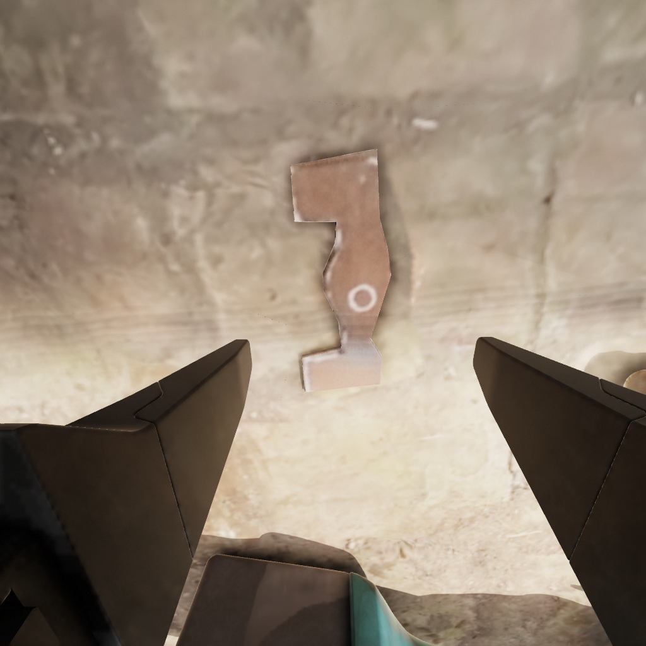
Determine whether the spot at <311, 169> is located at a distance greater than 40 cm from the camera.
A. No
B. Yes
A. No
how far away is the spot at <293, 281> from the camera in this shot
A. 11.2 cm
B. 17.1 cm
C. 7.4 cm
B. 17.1 cm
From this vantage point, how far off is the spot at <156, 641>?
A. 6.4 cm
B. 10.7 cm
A. 6.4 cm
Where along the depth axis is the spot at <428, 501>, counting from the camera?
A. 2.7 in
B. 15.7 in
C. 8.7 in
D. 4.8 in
C. 8.7 in
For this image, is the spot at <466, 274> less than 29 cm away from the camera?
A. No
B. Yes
B. Yes
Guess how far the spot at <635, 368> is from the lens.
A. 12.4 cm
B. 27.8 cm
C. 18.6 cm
C. 18.6 cm
